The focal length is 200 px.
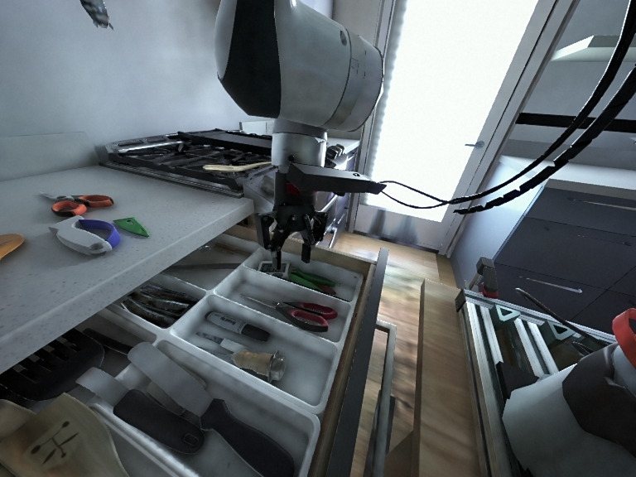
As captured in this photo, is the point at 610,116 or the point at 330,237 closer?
the point at 610,116

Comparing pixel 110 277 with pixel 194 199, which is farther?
pixel 194 199

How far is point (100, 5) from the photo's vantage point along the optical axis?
0.450 metres

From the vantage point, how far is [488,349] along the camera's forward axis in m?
0.340

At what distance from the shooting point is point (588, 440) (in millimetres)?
177

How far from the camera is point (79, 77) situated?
24.88 inches

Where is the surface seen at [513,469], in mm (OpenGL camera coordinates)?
(219, -259, -229)

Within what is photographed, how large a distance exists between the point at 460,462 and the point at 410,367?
0.965 m

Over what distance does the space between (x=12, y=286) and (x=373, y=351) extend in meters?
1.247

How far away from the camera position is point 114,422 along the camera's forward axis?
24.2 cm

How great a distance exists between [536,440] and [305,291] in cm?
35.1

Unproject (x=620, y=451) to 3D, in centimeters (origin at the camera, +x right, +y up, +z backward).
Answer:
(23.7, -16.7, -16.0)

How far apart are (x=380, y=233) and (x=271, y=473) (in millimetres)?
1995

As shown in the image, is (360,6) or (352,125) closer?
(352,125)

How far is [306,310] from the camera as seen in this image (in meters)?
0.406

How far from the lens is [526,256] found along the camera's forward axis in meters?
1.121

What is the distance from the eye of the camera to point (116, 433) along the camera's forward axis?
26.1cm
